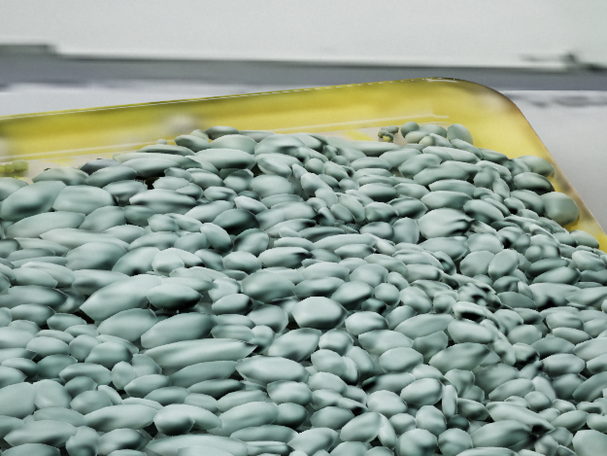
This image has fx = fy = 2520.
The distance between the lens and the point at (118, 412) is 656 mm.
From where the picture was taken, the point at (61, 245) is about 732 mm away.
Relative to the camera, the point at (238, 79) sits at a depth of 855 mm.
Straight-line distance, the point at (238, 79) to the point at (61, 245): 144 mm.
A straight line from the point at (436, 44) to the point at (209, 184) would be 168 mm long.
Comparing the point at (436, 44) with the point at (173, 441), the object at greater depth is the point at (436, 44).
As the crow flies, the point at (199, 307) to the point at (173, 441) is 57 mm.
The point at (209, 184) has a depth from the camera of 748 mm.
